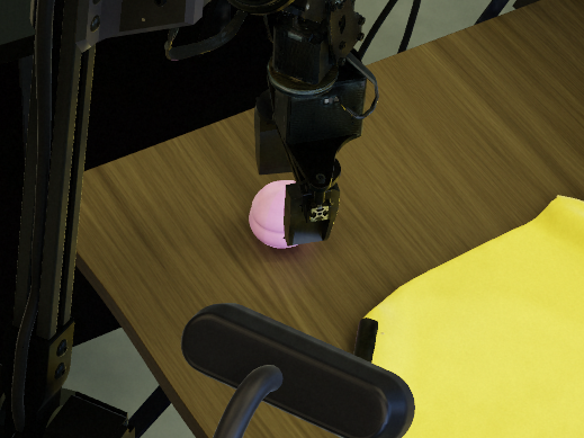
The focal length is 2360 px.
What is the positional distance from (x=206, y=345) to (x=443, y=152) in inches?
25.44

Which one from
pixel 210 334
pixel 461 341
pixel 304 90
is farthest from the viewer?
pixel 461 341

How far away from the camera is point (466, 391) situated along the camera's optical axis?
137.3 cm

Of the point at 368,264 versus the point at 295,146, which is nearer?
the point at 295,146

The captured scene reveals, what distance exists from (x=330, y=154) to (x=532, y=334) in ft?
0.58

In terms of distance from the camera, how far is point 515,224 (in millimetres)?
1474

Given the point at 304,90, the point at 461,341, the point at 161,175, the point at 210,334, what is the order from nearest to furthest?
1. the point at 210,334
2. the point at 304,90
3. the point at 461,341
4. the point at 161,175

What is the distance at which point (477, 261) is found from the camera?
1447 millimetres

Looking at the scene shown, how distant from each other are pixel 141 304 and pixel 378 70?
0.26m

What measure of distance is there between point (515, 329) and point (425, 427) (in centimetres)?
9.6

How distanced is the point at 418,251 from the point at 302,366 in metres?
0.58

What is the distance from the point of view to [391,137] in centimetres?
152.6

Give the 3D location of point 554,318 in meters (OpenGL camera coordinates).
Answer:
(0.158, -0.060, -1.417)

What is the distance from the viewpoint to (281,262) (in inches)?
56.84

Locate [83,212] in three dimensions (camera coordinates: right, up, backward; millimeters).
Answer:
(-129, 4, -1468)

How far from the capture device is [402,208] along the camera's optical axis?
4.857 feet

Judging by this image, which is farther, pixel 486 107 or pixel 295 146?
pixel 486 107

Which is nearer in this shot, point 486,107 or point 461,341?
point 461,341

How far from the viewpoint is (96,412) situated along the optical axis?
1.13 metres

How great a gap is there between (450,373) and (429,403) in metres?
0.03

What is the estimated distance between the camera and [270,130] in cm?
138.7

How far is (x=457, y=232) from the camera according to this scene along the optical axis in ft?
4.82

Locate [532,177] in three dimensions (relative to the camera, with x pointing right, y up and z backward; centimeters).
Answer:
(15.4, 2.7, -150.5)
